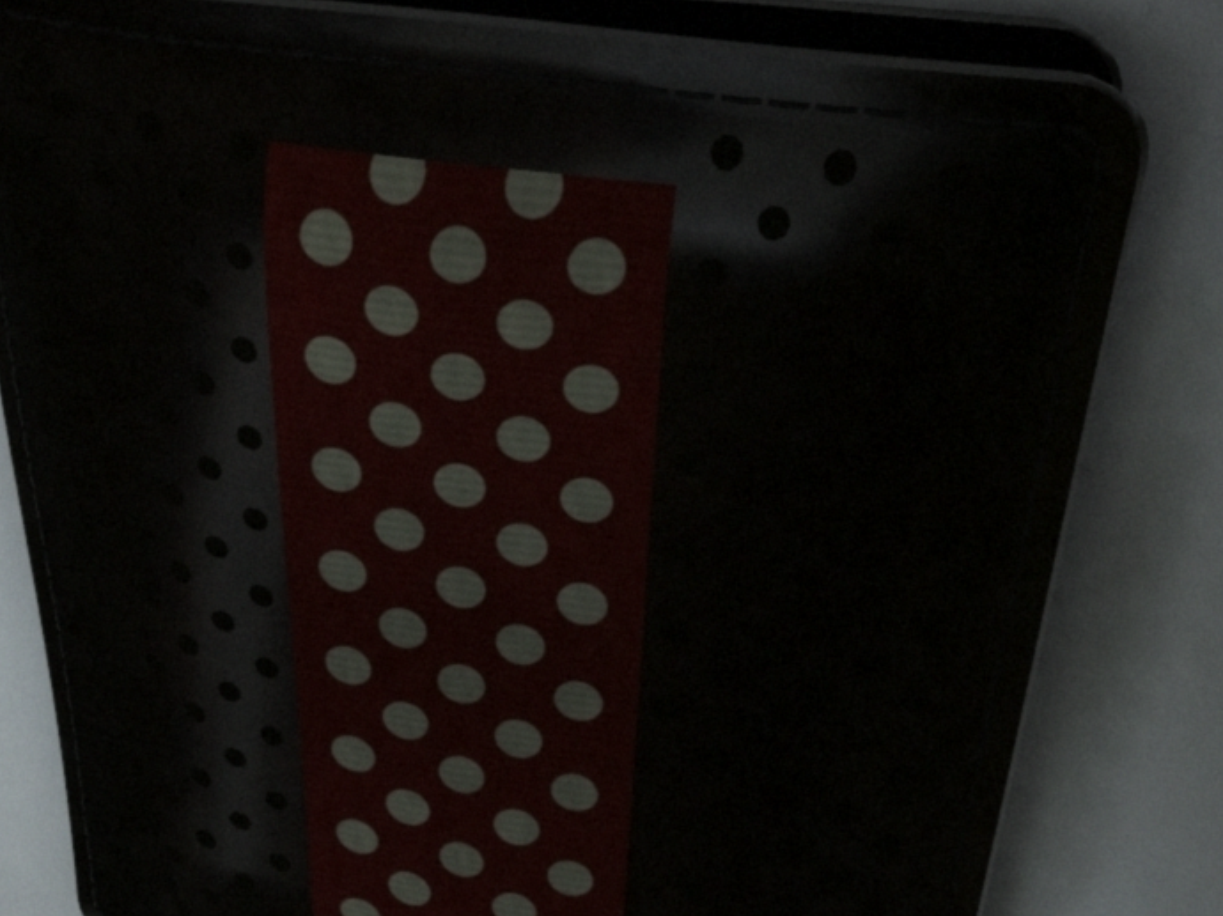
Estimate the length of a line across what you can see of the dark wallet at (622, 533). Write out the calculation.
Physical size ≈ 8.9 cm
Opposite edges: (16, 485), (1057, 569)
Size in pixels = √((1057 - 16)² + (569 - 485)²) = 1044 px
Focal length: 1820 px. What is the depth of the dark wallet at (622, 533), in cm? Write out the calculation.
Distance = focal length · physical size / size in pixels = 1820 · 8.9 / 1044 = 15.5 cm
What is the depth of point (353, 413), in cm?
14.2
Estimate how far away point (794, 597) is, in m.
0.143
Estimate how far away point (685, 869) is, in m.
0.161
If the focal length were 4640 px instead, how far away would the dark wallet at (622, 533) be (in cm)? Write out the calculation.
Distance = focal length · physical size / size in pixels = 4640 · 8.9 / 1044 = 39.6 cm
